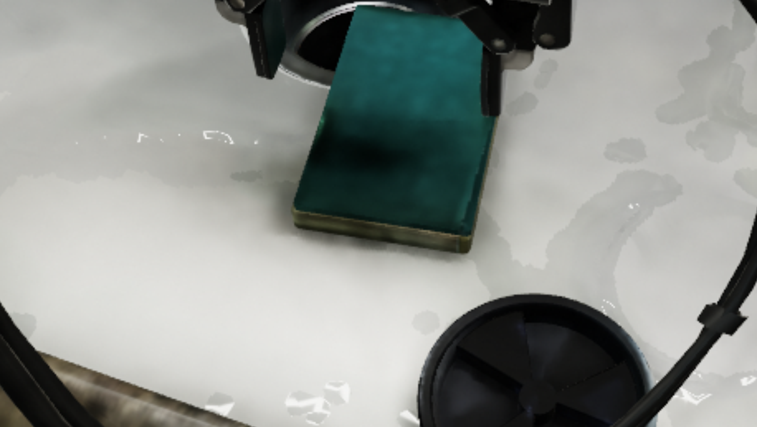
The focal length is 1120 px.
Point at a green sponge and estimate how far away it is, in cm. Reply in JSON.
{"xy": [377, 143], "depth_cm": 47.1}
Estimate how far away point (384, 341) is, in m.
0.44
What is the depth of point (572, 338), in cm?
43.8
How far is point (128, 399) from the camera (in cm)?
25.7
